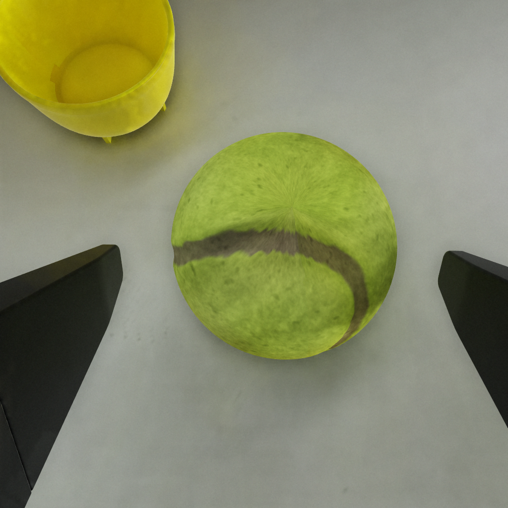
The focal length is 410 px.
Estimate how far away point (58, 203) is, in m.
0.156
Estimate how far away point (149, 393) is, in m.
0.140
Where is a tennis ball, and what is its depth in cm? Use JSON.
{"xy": [328, 256], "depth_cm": 9.0}
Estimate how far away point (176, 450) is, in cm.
13.6
